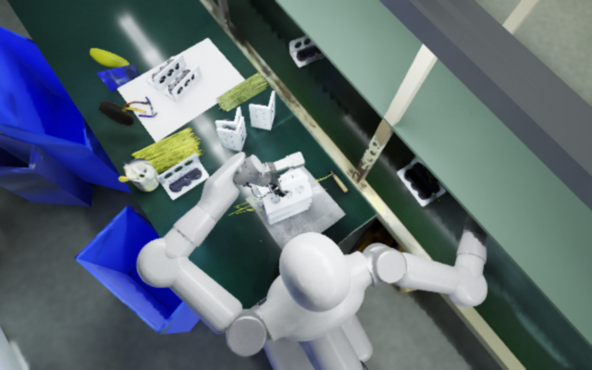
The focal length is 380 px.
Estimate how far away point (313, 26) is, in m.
1.253
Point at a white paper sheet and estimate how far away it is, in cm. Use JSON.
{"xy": [216, 75], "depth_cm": 179.5}
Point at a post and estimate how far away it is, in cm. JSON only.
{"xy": [365, 166], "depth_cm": 145.7}
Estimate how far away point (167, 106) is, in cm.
172.7
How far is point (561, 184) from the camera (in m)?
1.106
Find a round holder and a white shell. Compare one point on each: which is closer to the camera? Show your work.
Round holder: pixel (136, 171), depth ≈ 149.3 cm
White shell: pixel (164, 73), depth ≈ 170.1 cm
Compare the depths: 149.3 < 170.1
Closer to the camera: round holder
